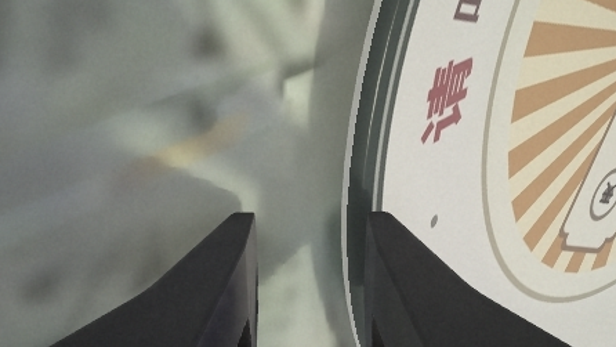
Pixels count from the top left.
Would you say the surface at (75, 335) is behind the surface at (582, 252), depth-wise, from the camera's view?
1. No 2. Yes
1
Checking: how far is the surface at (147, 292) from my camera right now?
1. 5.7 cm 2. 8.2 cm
2
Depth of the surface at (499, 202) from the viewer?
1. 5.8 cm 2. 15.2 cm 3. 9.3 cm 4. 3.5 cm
2
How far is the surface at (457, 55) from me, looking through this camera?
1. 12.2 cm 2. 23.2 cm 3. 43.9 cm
1
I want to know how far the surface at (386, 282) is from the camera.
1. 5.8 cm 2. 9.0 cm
2
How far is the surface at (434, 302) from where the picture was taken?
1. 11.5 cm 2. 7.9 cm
2
